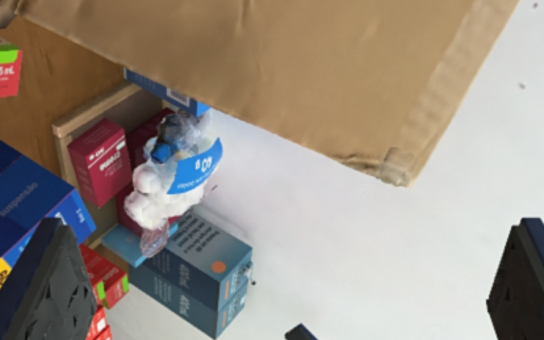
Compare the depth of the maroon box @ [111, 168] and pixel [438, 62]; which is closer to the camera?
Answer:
Closer: pixel [438, 62]
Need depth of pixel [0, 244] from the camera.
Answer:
Close to 36.7 centimeters.
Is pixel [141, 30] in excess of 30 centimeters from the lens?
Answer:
no
